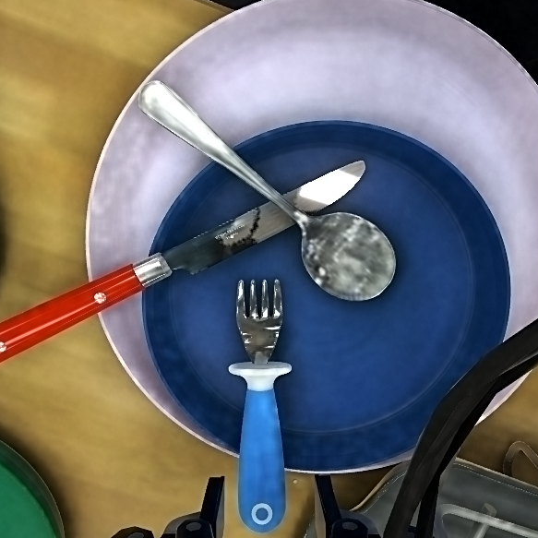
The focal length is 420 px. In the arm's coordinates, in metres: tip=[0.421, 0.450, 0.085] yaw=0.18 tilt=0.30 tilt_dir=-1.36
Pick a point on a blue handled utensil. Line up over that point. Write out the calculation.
Blue handled utensil: pixel (267, 446)
Spot straight below the gripper: (269, 461)
Offset right in the image ~ -0.002 m
Offset up in the image ~ 0.007 m
Image right, in the arm's axes = (cos(yaw), sin(yaw)) = (cos(0.18), sin(0.18)) = (0.984, 0.179)
Image up, in the arm's axes = (-sin(yaw), cos(yaw)) = (-0.179, 0.984)
Move = offset right * image right + offset up * image up = -0.002 * (0.984, 0.179) + 0.007 * (-0.179, 0.984) = (-0.003, 0.007) m
Target = tip + move = (0.421, 0.450) + (-0.003, 0.007) = (0.418, 0.457) m
Length of the move = sqrt((-0.003)**2 + 0.007**2) = 0.008 m
Lined up before moving (within 0.02 m)? 0.008 < 0.02, so yes
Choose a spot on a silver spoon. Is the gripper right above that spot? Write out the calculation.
Silver spoon: pixel (330, 245)
Spot straight below the gripper: (269, 461)
Offset right in the image ~ 0.032 m
Offset up in the image ~ 0.104 m
Image right, in the arm's axes = (cos(yaw), sin(yaw)) = (cos(0.18), sin(0.18)) = (0.984, 0.179)
Image up, in the arm's axes = (-sin(yaw), cos(yaw)) = (-0.179, 0.984)
Move = offset right * image right + offset up * image up = 0.032 * (0.984, 0.179) + 0.104 * (-0.179, 0.984) = (0.013, 0.108) m
Target = tip + move = (0.421, 0.450) + (0.013, 0.108) = (0.434, 0.558) m
Length of the move = sqrt(0.013**2 + 0.108**2) = 0.109 m
Lined up (within 0.02 m)? 0.109 >= 0.02, so no
